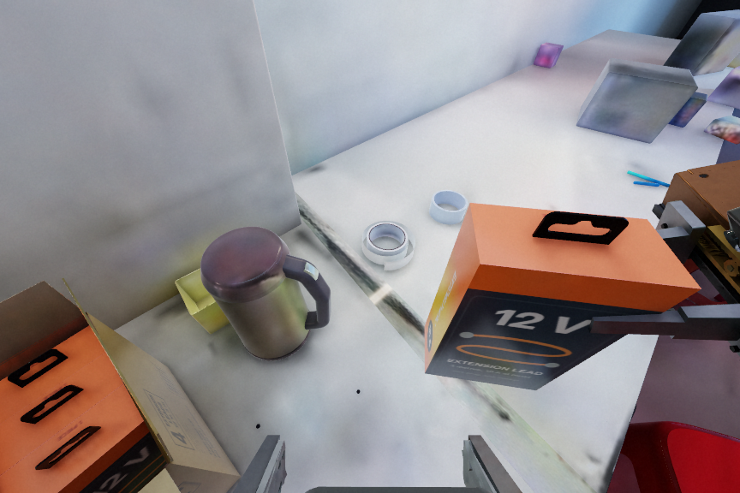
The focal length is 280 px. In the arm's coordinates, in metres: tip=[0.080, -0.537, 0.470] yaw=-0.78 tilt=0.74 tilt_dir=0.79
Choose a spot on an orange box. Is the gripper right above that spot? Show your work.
Orange box: at (516, 317)
Where the gripper would land: (364, 489)
Error right in the picture ~ 0.098 m
Error up in the picture ~ 0.079 m
Picture right, in the arm's axes = (cos(yaw), sin(yaw)) = (cos(-0.78), sin(-0.78)) = (0.711, -0.703)
Picture up, in the arm's axes = (-sin(yaw), cos(yaw)) = (0.703, 0.711)
Move = error right * picture right + error up * picture up = 0.098 * (0.711, -0.703) + 0.079 * (0.703, 0.711) = (0.125, -0.013) m
New position = tip + move = (0.080, -0.537) + (0.125, -0.013) = (0.205, -0.550) m
Distance to move = sqrt(0.125**2 + (-0.013)**2) = 0.126 m
Lined up (within 0.02 m)? 0.126 >= 0.02, so no
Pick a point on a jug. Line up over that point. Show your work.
Jug: at (289, 324)
Where the gripper would land: (364, 489)
Error right in the picture ~ -0.121 m
Error up in the picture ~ 0.196 m
Picture right, in the arm's axes = (cos(yaw), sin(yaw)) = (cos(-0.78), sin(-0.78)) = (0.711, -0.703)
Picture up, in the arm's axes = (-sin(yaw), cos(yaw)) = (0.703, 0.711)
Move = error right * picture right + error up * picture up = -0.121 * (0.711, -0.703) + 0.196 * (0.703, 0.711) = (0.052, 0.224) m
New position = tip + move = (0.080, -0.537) + (0.052, 0.224) = (0.132, -0.313) m
Distance to move = sqrt(0.052**2 + 0.224**2) = 0.230 m
Lined up before moving (within 0.02 m)? 0.230 >= 0.02, so no
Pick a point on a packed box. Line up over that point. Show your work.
Packed box: at (68, 405)
Where the gripper would land: (364, 489)
Error right in the picture ~ -0.305 m
Error up in the picture ~ 0.061 m
Picture right, in the arm's axes = (cos(yaw), sin(yaw)) = (cos(-0.78), sin(-0.78)) = (0.711, -0.703)
Picture up, in the arm's axes = (-sin(yaw), cos(yaw)) = (0.703, 0.711)
Move = error right * picture right + error up * picture up = -0.305 * (0.711, -0.703) + 0.061 * (0.703, 0.711) = (-0.174, 0.258) m
New position = tip + move = (0.080, -0.537) + (-0.174, 0.258) = (-0.094, -0.279) m
Distance to move = sqrt((-0.174)**2 + 0.258**2) = 0.311 m
Lined up before moving (within 0.02 m)? 0.311 >= 0.02, so no
